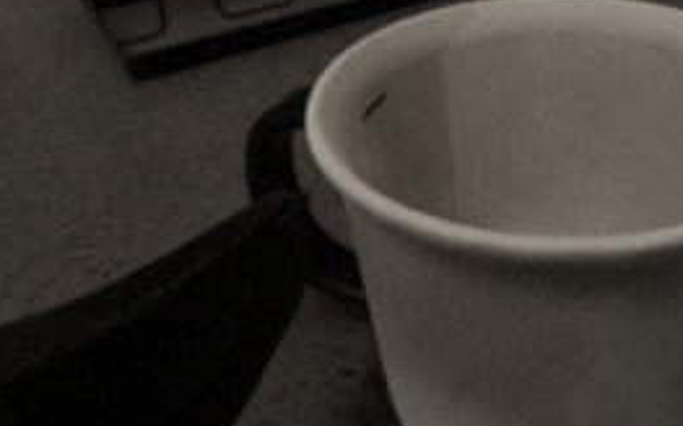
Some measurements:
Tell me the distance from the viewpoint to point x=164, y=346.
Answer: 9.9 cm
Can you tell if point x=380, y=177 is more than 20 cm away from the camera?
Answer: Nope
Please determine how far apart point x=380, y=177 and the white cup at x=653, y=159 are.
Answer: 7.4 cm
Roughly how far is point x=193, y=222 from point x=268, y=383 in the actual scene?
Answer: 8.1 cm
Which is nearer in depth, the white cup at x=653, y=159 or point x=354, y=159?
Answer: Point x=354, y=159
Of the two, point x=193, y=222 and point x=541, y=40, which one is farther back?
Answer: Point x=193, y=222
